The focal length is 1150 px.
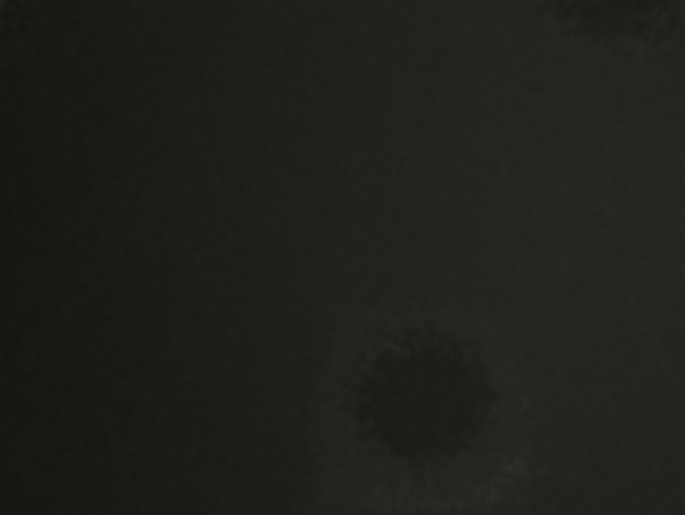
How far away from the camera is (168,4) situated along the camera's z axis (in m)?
0.101

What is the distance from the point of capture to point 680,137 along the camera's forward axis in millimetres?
96

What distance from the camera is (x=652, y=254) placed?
95 mm

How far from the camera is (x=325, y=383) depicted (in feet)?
0.313

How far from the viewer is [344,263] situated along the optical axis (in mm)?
97

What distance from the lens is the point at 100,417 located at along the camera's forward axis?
97mm

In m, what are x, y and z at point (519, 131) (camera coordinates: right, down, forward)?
(0.015, -0.011, 0.097)

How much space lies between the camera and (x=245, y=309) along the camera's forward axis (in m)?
0.097

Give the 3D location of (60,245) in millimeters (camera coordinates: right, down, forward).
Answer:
(-24, -1, 99)

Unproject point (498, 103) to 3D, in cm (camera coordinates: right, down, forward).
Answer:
(1.3, -1.3, 9.8)

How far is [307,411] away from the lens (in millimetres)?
95

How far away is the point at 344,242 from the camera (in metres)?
0.097
